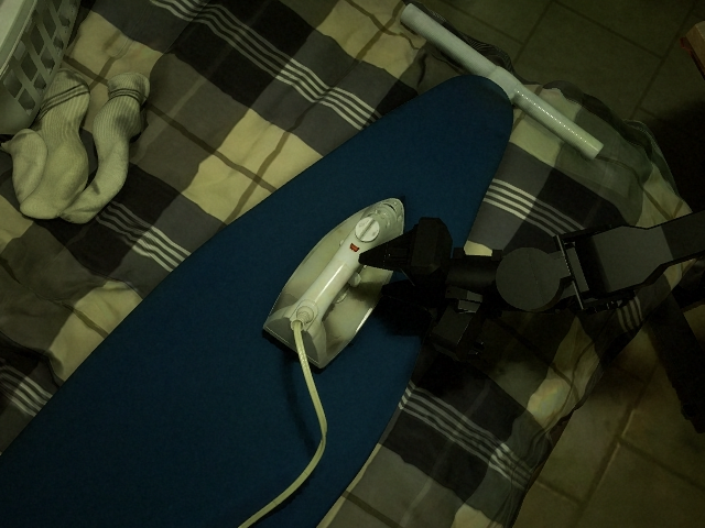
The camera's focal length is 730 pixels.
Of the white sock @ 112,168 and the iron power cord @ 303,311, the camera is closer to the iron power cord.
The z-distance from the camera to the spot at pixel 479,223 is 100.2cm.
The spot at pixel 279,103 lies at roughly 103.3cm from the camera.
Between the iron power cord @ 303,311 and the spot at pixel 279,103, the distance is 36.0cm.
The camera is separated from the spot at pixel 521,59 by 182.4cm.
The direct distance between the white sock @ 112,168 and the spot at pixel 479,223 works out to 50.3cm.
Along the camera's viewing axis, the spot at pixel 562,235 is 71.4cm out.
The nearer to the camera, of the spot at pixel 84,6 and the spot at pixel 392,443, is the spot at pixel 392,443.
